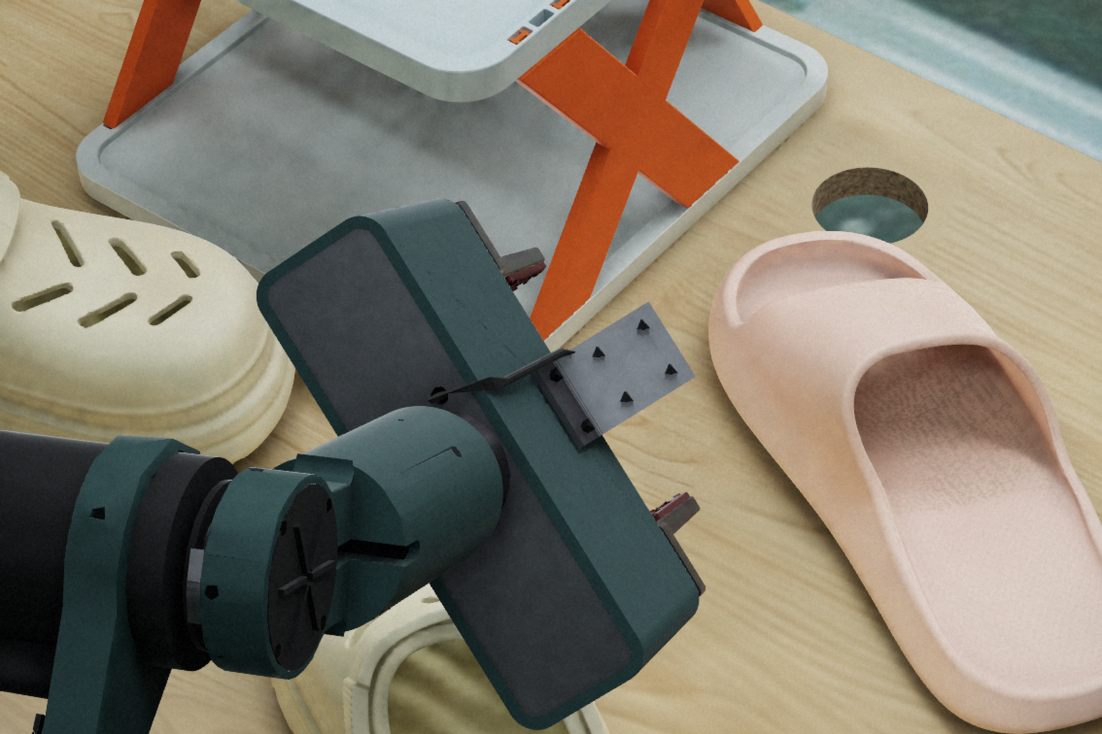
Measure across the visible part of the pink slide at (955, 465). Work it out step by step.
Real span ≈ 9.9 cm
Opposite edges: (839, 545), (1051, 400)
Apparent span = √((1051 − 839)² + (545 − 400)²) = 257 px
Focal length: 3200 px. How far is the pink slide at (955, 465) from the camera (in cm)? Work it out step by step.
Depth = focal length × real span ÷ apparent span = 3200 × 9.9 ÷ 257 = 123.3 cm
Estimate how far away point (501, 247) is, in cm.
136.0
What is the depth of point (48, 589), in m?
0.78
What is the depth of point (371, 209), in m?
1.38
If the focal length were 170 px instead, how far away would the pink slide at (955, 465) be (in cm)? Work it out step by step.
Depth = focal length × real span ÷ apparent span = 170 × 9.9 ÷ 257 = 6.5 cm
